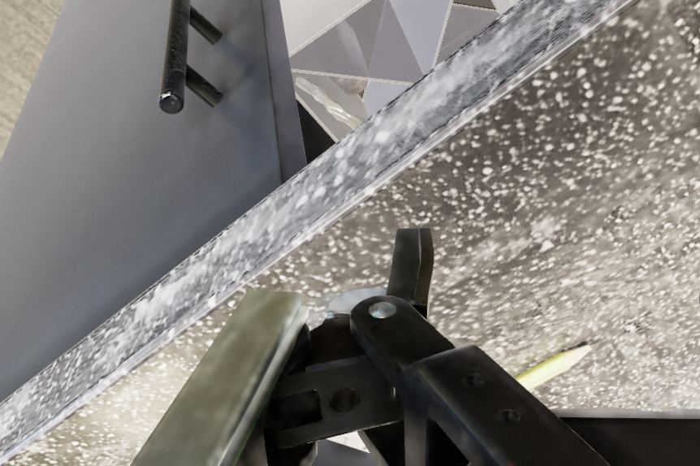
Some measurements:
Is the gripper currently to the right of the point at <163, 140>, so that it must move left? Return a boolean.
true
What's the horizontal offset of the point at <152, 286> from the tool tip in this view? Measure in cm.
14.3 cm to the left
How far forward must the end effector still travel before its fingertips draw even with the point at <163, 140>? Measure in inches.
approximately 8.4 in
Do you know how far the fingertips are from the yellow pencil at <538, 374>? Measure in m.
approximately 0.139 m
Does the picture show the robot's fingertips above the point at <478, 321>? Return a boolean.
true
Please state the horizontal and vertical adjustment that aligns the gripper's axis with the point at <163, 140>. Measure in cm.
18.6 cm to the left, then 3.7 cm down
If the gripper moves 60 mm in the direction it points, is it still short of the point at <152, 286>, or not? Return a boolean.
true
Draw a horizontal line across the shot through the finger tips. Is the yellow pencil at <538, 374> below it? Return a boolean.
true
